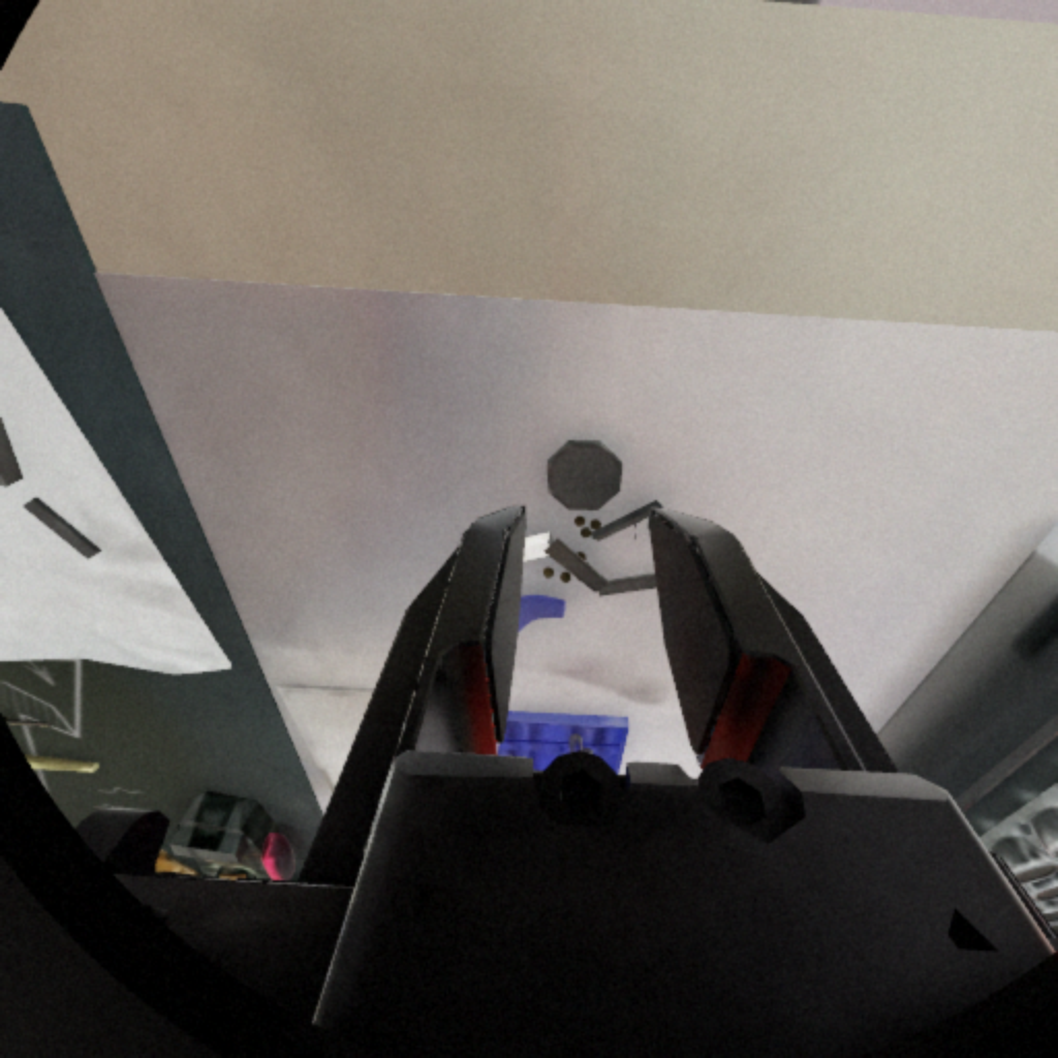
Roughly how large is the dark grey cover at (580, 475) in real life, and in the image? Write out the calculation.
Real size ≈ 2.1 cm
Opposite edges: (548, 475), (621, 475)
Size in the image = 621 - 548 = 73 px
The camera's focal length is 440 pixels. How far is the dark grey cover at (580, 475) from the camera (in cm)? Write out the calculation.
Depth = focal length · real size / size in the image = 440 · 2.1 / 73 = 12.7 cm
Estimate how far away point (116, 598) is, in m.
0.165
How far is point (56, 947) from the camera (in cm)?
1.1
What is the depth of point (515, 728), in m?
0.197
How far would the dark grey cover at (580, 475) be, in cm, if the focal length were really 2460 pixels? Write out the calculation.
Depth = focal length · real size / size in the image = 2460 · 2.1 / 73 = 70.8 cm
